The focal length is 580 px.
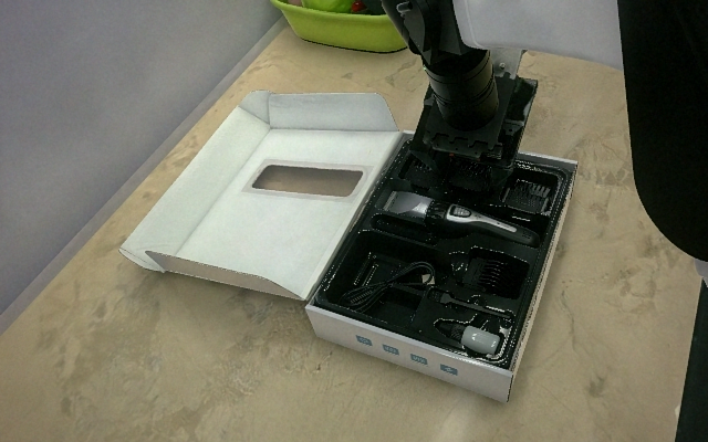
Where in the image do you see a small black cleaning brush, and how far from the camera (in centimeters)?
[437,297], 57.2 centimeters

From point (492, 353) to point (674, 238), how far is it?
0.284m

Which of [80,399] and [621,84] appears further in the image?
[621,84]

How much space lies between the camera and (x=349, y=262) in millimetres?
623

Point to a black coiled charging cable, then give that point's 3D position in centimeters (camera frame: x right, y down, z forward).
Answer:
(347,301), at (-0.7, 8.6, 62.4)

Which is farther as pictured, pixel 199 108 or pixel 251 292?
pixel 199 108

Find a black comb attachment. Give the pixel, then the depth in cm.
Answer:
[528,203], 63.6 cm

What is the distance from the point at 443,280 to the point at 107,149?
48.0cm

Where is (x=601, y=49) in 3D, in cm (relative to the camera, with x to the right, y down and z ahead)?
(12.2, -8.5, 28.6)

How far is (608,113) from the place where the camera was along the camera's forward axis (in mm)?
773

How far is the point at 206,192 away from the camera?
2.464 feet

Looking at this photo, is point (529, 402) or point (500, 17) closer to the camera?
point (500, 17)

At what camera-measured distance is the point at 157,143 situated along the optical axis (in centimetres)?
85.3

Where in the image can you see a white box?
[266, 176]

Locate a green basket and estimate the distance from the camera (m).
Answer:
(360, 27), 0.890 m

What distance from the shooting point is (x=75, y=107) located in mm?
715

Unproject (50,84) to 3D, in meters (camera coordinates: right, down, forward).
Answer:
(-0.355, -0.160, 0.676)

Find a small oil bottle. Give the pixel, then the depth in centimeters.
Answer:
(472, 338), 52.8 centimeters

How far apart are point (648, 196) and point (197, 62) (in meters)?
0.758

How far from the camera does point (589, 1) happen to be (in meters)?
0.281

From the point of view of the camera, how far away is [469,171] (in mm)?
655

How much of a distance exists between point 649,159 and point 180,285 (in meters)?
0.565

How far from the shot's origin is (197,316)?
2.174 ft
